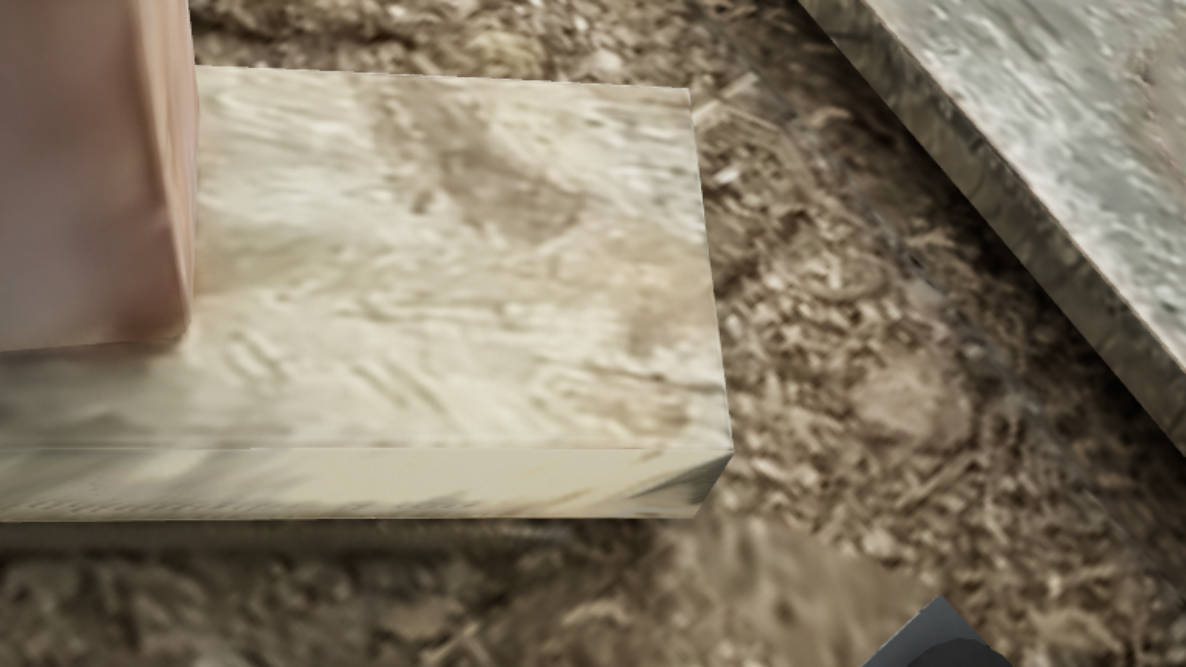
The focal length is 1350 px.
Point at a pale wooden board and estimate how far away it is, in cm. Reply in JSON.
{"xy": [498, 221], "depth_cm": 26.2}
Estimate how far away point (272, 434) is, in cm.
23.3
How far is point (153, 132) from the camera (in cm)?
19.0
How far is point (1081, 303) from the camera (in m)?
0.298
